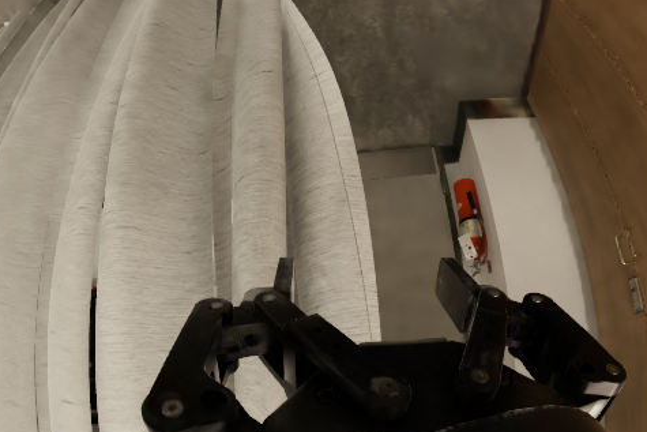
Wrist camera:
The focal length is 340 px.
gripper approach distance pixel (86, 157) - 20.3 cm
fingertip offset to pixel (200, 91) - Left by 16.9 cm / up by 11.5 cm / forward by 30.5 cm
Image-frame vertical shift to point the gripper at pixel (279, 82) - Up
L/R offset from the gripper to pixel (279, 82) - Left by 5.5 cm
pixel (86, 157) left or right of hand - Left
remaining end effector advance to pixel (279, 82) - 21.5 cm
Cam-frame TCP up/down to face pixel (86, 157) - Up
